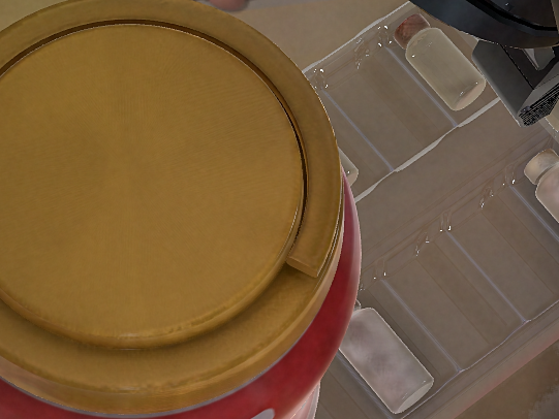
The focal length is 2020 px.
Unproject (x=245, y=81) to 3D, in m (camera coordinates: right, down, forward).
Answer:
(-0.010, -0.037, 0.588)

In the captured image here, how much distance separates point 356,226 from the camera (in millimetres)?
619

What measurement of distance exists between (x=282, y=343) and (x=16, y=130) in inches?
3.83

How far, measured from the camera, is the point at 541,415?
0.786 m

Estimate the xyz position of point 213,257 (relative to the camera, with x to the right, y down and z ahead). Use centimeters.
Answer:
(-1.8, 1.3, 56.5)

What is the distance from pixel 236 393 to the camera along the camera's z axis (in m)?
0.583

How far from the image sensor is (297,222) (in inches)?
22.59

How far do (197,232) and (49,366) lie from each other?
56 mm

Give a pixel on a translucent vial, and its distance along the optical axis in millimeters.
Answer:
(421, 50), 823 millimeters

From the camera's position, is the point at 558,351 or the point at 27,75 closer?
the point at 27,75

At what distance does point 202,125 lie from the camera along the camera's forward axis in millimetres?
581

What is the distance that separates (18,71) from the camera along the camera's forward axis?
0.585 m

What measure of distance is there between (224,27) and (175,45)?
0.016m

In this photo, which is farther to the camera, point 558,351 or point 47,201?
point 558,351

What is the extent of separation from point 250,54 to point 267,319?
0.265 ft

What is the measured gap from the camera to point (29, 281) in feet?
1.835

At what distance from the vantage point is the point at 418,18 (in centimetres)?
83.0

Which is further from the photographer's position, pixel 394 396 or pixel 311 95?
pixel 394 396
